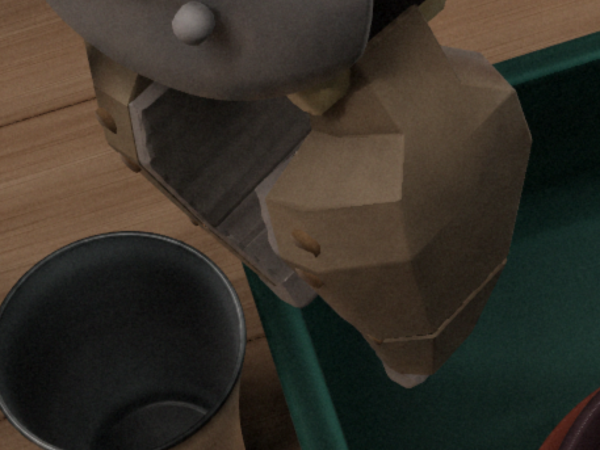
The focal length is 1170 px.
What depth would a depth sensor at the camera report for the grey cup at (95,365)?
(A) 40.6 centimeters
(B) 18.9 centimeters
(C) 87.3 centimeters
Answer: A
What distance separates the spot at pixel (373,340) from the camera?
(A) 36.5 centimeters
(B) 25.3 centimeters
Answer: B
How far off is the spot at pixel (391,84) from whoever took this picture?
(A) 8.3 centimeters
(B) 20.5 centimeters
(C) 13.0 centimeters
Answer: B
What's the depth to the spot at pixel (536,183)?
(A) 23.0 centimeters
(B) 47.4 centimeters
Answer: B
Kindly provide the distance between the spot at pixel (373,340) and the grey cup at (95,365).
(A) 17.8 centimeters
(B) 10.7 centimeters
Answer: A
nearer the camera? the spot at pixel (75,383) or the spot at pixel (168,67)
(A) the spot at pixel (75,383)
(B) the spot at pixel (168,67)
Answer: B
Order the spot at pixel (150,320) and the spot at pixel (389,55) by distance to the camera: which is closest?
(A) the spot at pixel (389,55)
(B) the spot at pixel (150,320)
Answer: A
